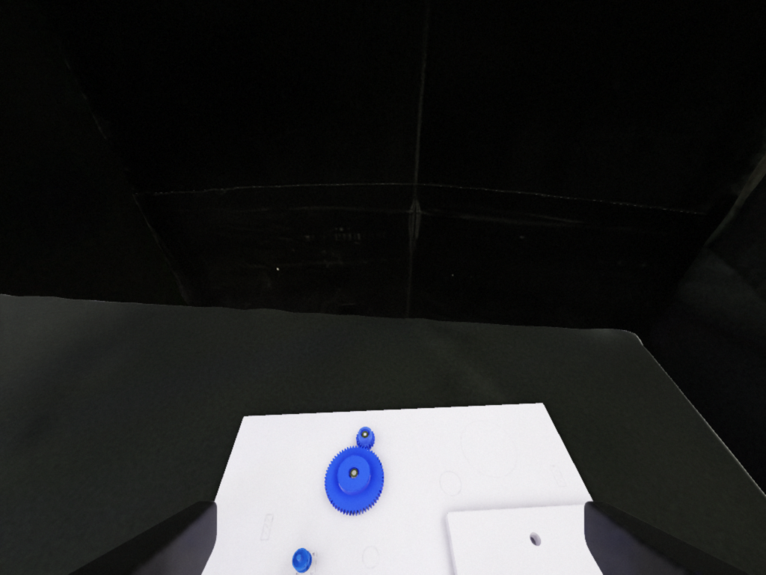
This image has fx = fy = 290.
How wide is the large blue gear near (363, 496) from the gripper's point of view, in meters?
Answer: Around 0.061 m across.
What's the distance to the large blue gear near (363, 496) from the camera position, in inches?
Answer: Looks like 11.3 in.
